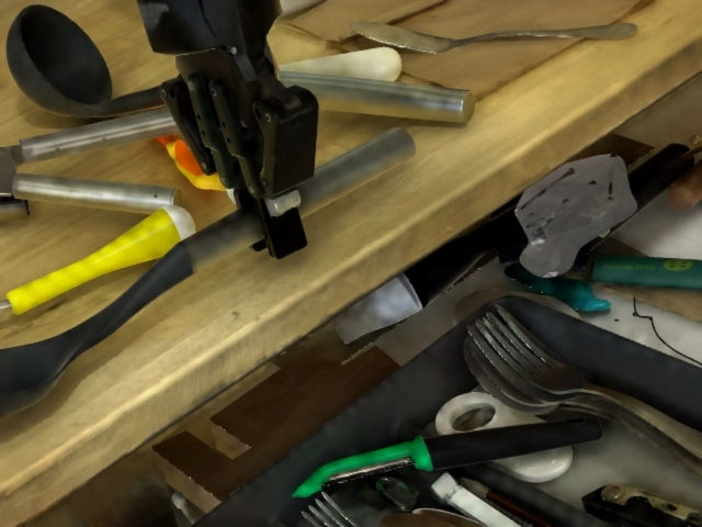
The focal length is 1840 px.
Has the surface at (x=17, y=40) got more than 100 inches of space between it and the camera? no
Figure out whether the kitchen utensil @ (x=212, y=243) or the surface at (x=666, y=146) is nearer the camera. The kitchen utensil @ (x=212, y=243), by the look of it.
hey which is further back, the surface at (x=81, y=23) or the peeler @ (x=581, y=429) That's the surface at (x=81, y=23).
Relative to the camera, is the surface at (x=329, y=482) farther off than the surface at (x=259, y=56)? yes
